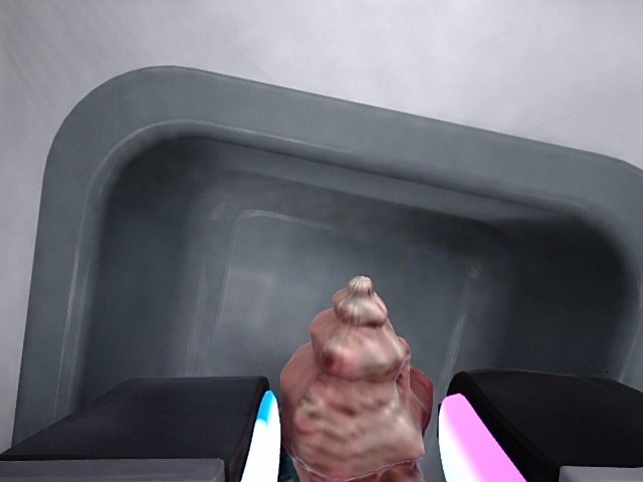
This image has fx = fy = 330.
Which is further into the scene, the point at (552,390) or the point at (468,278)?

point at (468,278)

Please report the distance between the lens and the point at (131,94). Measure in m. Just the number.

0.086

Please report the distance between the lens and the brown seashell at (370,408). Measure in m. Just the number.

0.048

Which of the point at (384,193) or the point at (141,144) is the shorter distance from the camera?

point at (141,144)

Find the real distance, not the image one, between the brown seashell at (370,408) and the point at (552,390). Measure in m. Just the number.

0.028

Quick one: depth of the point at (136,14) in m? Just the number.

0.087

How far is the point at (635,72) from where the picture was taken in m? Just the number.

0.086

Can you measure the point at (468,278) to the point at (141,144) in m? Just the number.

0.138

